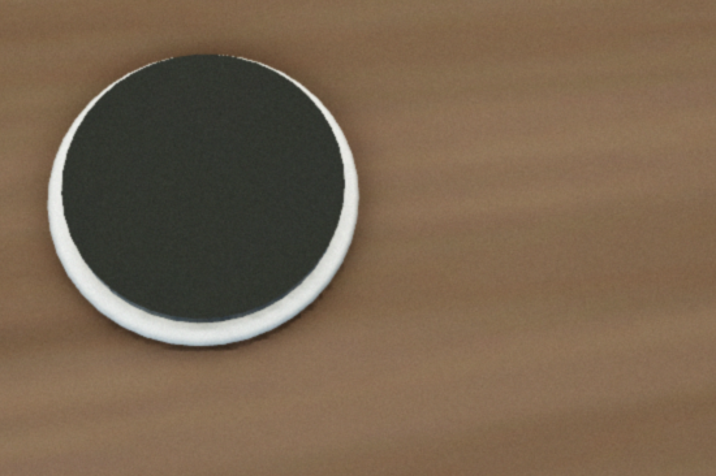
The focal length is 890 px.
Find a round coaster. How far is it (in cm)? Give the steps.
Position in the image: (251, 216)
Edges: (48, 200), (359, 200)
Apparent span = 359 - 48 = 311 px
Real span ≈ 4.8 cm
Distance = focal length × real span / apparent span = 890 × 4.8 / 311 = 13.7 cm
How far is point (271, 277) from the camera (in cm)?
13.3
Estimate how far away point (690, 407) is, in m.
0.143
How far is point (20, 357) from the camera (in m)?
0.131
